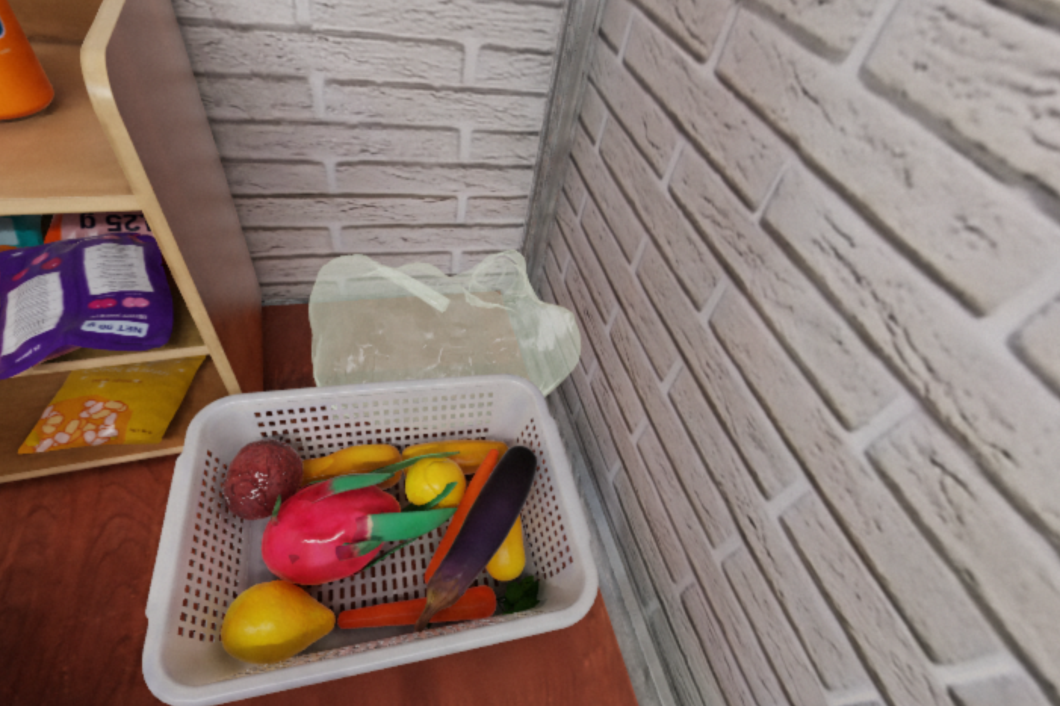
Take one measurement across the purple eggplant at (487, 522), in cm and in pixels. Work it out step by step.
Actual size ~ 17.6 cm
Opposite edges: (436, 613), (530, 449)
Size in the image = sqrt((530 - 436)**2 + (613 - 449)**2) = 189 px
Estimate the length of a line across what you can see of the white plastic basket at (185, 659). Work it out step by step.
Actual size ~ 35.6 cm
Opposite edges: (156, 564), (572, 474)
Size in the image = sqrt((572 - 156)**2 + (564 - 474)**2) = 426 px
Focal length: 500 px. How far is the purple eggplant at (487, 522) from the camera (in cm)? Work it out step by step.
Depth = focal length * actual size / size in the image = 500 * 17.6 / 189 = 46.6 cm
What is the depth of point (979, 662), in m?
0.238
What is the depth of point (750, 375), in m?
0.362
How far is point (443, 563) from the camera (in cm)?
44.9
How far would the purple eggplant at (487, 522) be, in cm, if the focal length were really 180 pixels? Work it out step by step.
Depth = focal length * actual size / size in the image = 180 * 17.6 / 189 = 16.8 cm
